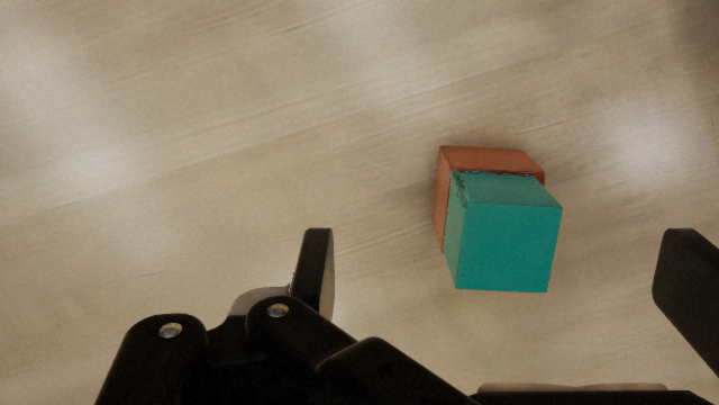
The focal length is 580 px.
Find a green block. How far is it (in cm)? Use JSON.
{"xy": [499, 252], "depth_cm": 27.0}
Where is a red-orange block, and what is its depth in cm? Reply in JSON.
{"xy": [466, 155], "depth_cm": 32.8}
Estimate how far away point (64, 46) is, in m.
0.330
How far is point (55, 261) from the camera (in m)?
0.375
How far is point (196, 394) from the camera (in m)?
0.102
